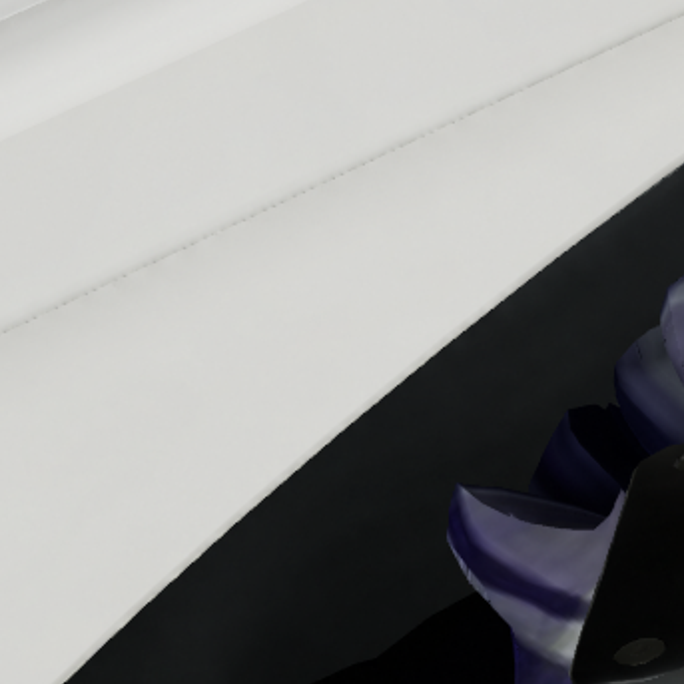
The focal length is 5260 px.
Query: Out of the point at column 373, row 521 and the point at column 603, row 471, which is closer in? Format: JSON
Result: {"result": "point at column 603, row 471"}
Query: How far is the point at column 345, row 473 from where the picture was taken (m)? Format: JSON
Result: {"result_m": 1.181}
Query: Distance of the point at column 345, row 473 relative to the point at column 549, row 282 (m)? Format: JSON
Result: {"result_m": 0.066}
